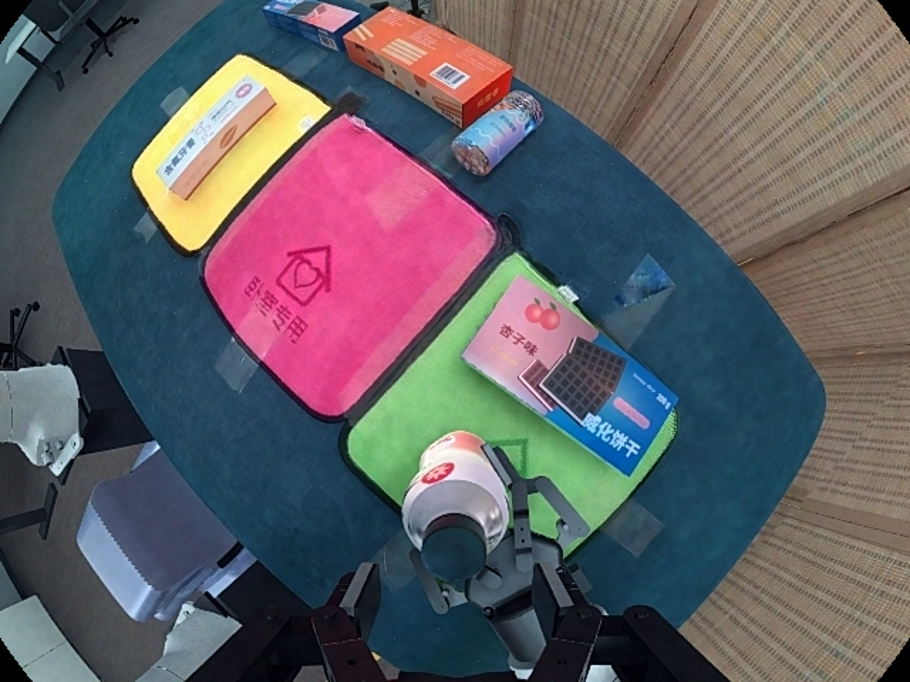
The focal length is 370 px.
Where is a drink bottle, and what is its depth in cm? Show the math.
Location: (462, 466)
Endpoints: (406, 489), (506, 493)
Size in pixels = sqrt((506 - 406)^2 + (493 - 489)^2) = 100 px
Real size: about 5.8 cm
Distance from the camera = focal length * real size / size in pixels = 370 * 5.8 / 100 = 21.5 cm
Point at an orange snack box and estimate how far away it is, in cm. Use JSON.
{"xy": [461, 76], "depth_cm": 36.6}
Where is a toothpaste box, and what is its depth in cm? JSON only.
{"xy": [182, 158], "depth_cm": 37.3}
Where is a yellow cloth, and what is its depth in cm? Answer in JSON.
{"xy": [277, 130], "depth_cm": 41.7}
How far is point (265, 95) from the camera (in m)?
0.391
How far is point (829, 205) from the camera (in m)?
0.410
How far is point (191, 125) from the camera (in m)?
0.425
